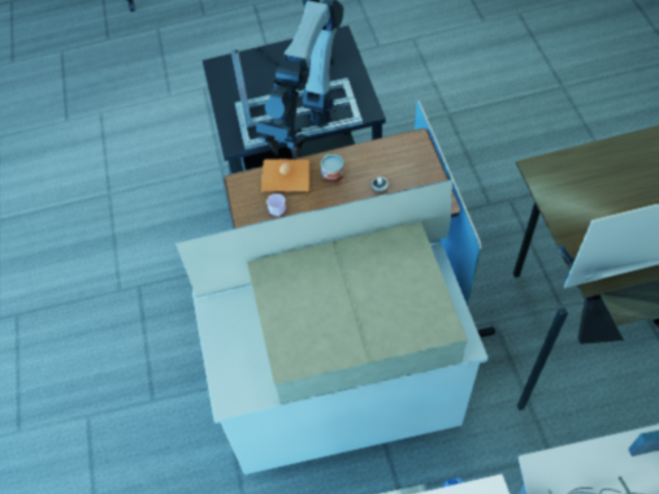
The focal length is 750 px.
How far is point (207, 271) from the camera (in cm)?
212.8
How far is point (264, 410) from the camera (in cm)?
202.2
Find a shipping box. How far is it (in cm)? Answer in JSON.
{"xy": [342, 298], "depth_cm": 200.7}
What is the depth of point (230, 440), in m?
2.199
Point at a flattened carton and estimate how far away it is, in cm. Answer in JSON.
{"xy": [232, 248], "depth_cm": 206.0}
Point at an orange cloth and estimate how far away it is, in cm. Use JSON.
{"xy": [271, 173], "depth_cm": 229.0}
